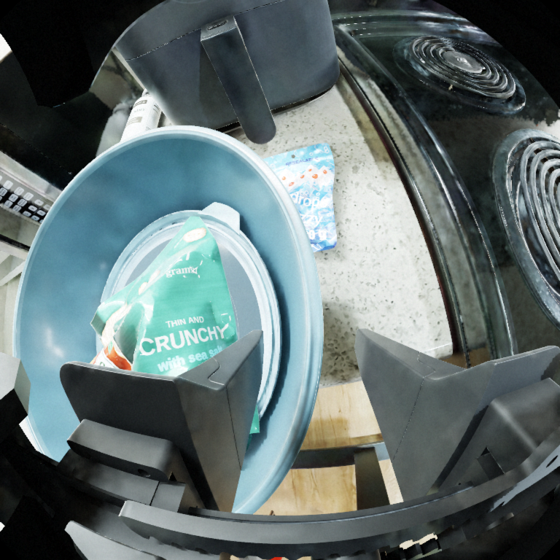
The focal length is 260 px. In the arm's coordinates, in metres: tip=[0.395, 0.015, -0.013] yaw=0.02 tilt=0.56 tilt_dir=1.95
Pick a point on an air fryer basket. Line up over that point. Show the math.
Air fryer basket: pixel (282, 46)
Where the gripper would land: (311, 341)
Error right in the image ≈ -0.014 m
Error up in the image ≈ 0.287 m
Image right, in the arm's axes = (cos(yaw), sin(yaw)) = (cos(0.02), sin(0.02)) = (1.000, 0.020)
Image up, in the arm's axes = (-sin(yaw), cos(yaw)) = (-0.020, 1.000)
Move = error right × image right + error up × image up = -0.014 × (1.000, 0.020) + 0.287 × (-0.020, 1.000) = (-0.020, 0.287) m
Goal = tip + move = (0.395, 0.015) + (-0.020, 0.287) = (0.375, 0.302) m
Length of the move = √((-0.020)² + 0.287²) = 0.288 m
Lined up already (within 0.02 m)? 0.288 ≥ 0.02, so no
